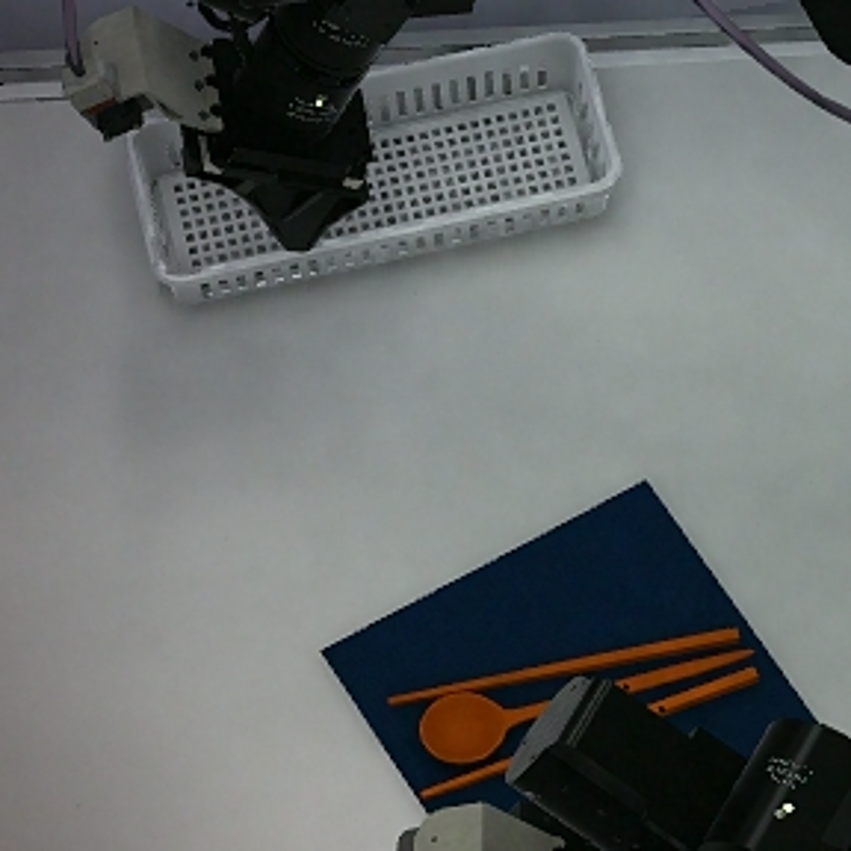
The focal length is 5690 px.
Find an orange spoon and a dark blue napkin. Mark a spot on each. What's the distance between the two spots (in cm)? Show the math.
Orange spoon: pixel (480, 731), depth ≈ 296.5 cm
Dark blue napkin: pixel (556, 604), depth ≈ 300.8 cm
Gap across the image ≈ 7.6 cm
Depth gap = 300.8 - 296.5 = 4.3 cm
Total distance = sqrt(gap across the image^2 + depth gap^2) = sqrt(7.6^2 + 4.3^2) = 8.7 cm
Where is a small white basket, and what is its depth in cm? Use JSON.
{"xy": [258, 276], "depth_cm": 311.5}
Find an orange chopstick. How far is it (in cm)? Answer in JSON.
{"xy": [728, 684], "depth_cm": 297.2}
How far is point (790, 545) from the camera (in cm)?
302.9
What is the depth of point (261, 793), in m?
2.953
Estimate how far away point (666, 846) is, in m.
2.475
